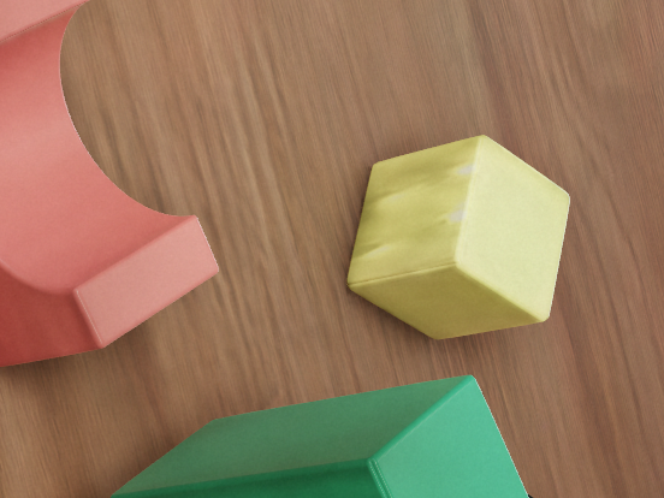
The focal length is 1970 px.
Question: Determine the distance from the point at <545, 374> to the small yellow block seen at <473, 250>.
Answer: That's roughly 6.7 centimeters.

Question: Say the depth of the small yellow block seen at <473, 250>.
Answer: Approximately 37.0 centimeters.

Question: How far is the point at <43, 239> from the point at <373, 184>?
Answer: Estimated: 9.4 centimeters.

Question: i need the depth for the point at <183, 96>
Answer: About 36.6 centimeters from the camera.

